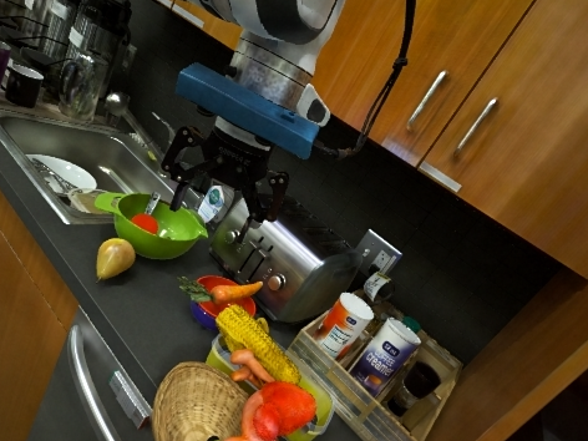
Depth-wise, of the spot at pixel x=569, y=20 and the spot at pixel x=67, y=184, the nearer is the spot at pixel x=569, y=20.
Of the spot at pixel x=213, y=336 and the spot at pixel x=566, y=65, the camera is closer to the spot at pixel x=566, y=65.
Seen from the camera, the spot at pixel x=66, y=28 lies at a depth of 136.9 cm.
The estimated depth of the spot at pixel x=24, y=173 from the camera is 87.4 cm.
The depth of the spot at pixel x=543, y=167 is 55.5 cm.
